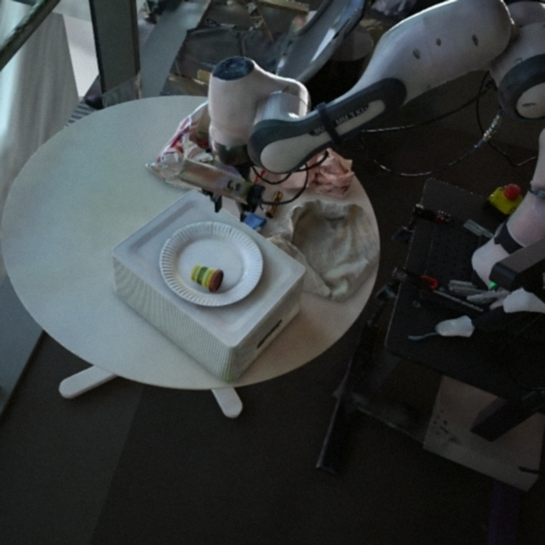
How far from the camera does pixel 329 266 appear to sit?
1.377 metres

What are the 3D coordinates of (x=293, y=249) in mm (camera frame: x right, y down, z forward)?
(54, -59, 1356)

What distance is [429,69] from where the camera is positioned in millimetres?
767

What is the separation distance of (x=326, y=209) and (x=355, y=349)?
0.848 m

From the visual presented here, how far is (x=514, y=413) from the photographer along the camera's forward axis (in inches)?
61.70

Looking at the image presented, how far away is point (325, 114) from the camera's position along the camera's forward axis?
785 millimetres

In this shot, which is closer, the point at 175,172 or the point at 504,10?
the point at 504,10

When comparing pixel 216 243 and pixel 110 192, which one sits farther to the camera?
pixel 110 192

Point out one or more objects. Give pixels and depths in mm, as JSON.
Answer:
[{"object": "white paper plate", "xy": [220, 250], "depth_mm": 1173}, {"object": "crumpled grey towel", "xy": [333, 261], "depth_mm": 1389}, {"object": "small yellow tub", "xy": [199, 272], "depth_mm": 1083}]

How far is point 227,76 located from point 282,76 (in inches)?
66.86

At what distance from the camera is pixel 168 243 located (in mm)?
1140

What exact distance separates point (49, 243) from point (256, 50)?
166.1cm

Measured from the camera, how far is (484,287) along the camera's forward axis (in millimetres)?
1234

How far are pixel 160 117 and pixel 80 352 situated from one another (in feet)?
2.664

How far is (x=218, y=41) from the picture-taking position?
2.495 metres

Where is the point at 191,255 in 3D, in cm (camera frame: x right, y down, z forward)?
(-18.0, -3.9, 115.3)

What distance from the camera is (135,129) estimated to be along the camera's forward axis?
1.573 m

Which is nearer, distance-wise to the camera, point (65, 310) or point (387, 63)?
point (387, 63)
